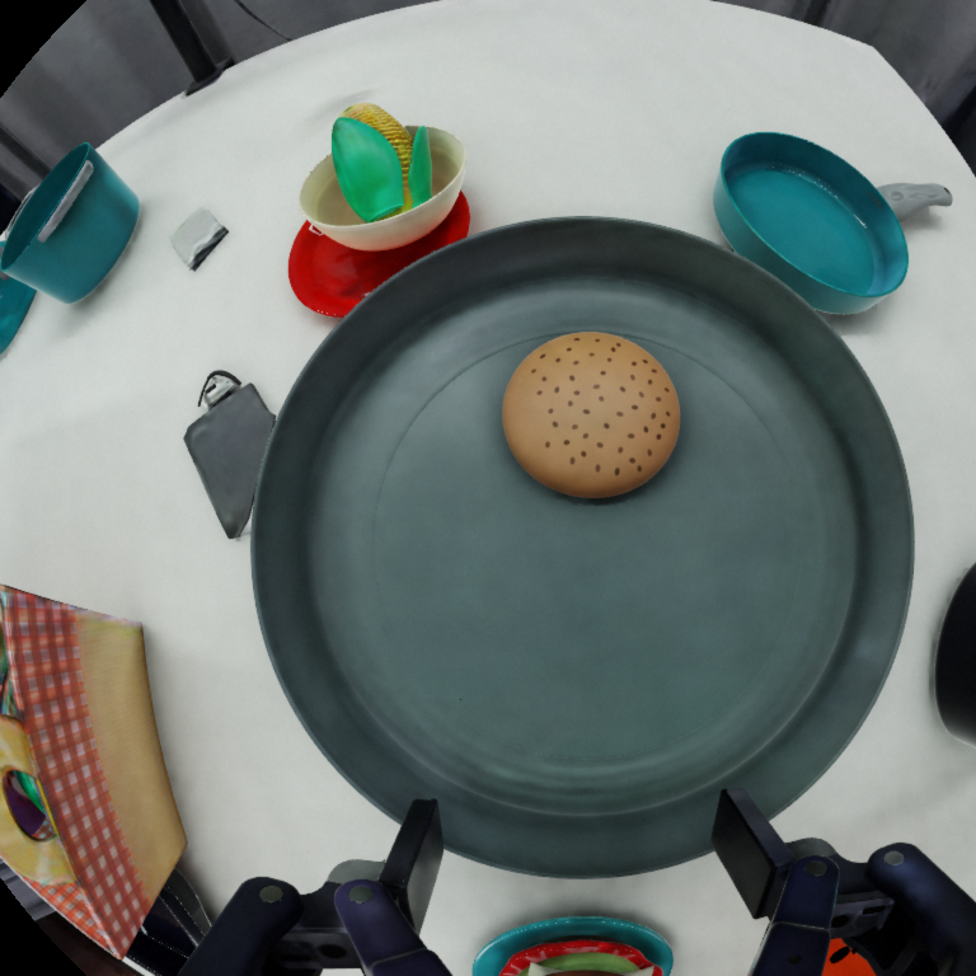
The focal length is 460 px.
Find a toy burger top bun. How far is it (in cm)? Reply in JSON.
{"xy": [601, 447], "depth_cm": 15.3}
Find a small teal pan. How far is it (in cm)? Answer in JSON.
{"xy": [772, 219], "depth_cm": 19.5}
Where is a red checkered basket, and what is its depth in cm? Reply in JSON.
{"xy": [104, 684], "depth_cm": 13.3}
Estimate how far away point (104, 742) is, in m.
0.120
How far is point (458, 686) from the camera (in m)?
0.162
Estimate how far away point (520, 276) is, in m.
0.178
